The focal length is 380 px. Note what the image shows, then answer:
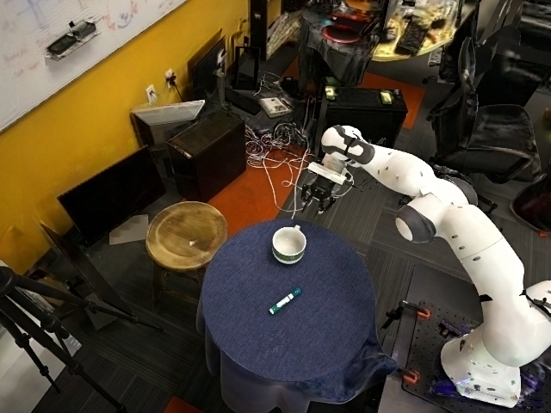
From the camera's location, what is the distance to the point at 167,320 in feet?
6.453

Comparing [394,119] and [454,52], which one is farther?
[454,52]

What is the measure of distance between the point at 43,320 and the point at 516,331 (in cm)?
116.4

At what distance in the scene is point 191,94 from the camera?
9.320 ft

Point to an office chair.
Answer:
(504, 155)

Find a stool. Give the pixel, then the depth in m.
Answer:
[179,249], 1.556 m

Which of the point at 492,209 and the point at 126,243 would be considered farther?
the point at 492,209

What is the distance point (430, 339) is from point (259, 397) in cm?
61.7

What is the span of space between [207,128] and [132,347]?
1.254 meters

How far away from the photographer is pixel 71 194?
1827 mm

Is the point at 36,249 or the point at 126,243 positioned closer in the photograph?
the point at 36,249

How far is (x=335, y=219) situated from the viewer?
242.3cm

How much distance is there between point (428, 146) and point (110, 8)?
2311 mm

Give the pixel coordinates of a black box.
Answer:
(215, 160)

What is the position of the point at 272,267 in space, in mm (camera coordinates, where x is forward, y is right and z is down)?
(1363, -11, 221)

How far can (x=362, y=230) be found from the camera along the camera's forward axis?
2384 mm

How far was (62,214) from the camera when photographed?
2070mm

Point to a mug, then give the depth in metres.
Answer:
(294,248), 1.408 metres

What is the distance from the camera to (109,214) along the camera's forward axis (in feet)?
6.679

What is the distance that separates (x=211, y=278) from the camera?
1326mm

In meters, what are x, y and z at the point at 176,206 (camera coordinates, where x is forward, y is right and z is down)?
(1.684, -0.443, 0.002)
